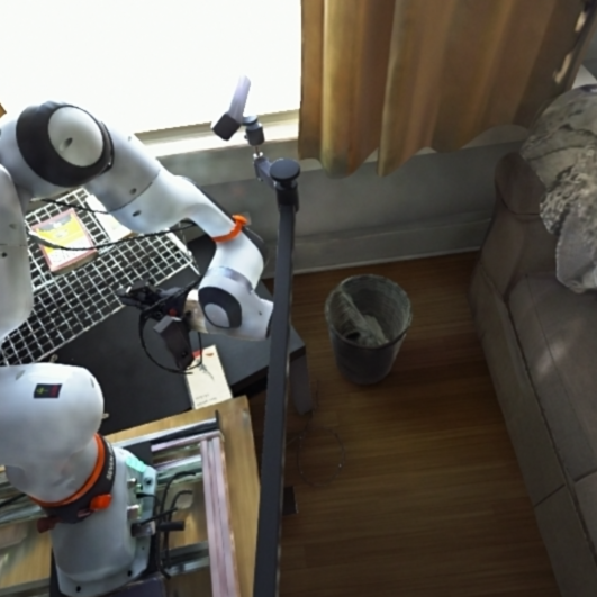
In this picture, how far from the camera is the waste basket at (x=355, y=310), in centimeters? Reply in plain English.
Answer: Estimated at 173 cm.
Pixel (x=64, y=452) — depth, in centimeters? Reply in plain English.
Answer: Pixel (x=64, y=452) sits about 52 cm away.
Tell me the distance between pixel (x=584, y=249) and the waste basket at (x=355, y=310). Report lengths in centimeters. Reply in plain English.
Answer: Roughly 73 cm.
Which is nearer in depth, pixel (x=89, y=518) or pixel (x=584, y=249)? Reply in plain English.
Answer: Pixel (x=89, y=518) is nearer.
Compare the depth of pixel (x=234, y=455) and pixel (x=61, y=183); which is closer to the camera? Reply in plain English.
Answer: Pixel (x=61, y=183) is nearer.
